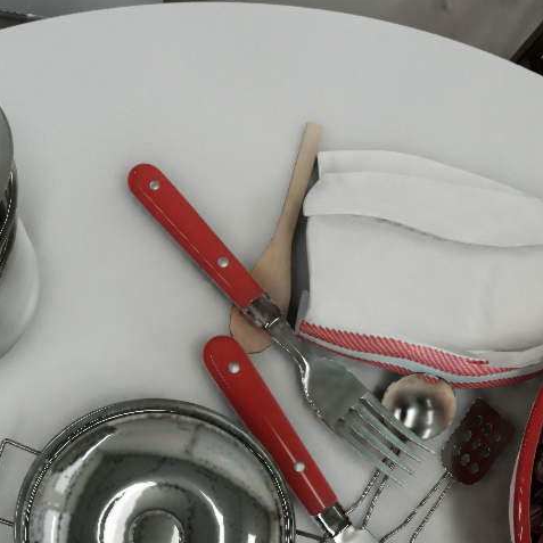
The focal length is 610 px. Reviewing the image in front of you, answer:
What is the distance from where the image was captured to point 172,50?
327 millimetres

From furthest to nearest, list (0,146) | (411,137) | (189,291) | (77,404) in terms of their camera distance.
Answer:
(411,137)
(189,291)
(77,404)
(0,146)

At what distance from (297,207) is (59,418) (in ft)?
0.49

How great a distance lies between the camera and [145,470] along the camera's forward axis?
0.645 feet

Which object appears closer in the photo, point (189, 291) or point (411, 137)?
point (189, 291)

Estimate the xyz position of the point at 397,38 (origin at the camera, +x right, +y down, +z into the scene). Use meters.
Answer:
(0.084, -0.143, 0.359)

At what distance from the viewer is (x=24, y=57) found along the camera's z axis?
12.21 inches

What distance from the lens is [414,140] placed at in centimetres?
32.9

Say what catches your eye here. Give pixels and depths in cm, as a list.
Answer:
- slotted turner (487,413): 27.2 cm
- dish towel (503,271): 27.6 cm
- red handled knife (299,461): 24.4 cm

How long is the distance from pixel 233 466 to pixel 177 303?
92 millimetres

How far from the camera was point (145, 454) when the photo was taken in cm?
19.9

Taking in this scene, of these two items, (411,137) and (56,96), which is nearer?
(56,96)

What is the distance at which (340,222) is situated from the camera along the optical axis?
27.2 cm

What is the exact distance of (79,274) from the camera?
0.27 m

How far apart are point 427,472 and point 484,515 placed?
0.120 feet

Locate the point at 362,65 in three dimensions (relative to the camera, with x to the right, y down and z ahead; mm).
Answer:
(57, -120, 345)

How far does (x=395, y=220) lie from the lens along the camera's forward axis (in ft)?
0.90

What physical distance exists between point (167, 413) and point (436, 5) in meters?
1.13
